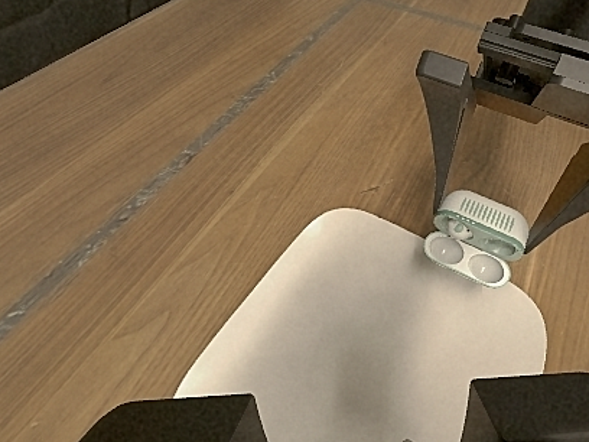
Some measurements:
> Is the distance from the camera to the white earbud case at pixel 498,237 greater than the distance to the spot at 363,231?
No
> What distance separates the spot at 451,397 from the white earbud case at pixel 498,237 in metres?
0.118
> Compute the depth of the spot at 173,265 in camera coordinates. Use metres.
0.327
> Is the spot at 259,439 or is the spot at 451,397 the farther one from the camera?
spot at 451,397
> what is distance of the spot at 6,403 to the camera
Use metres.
0.293
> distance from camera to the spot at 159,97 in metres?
0.462
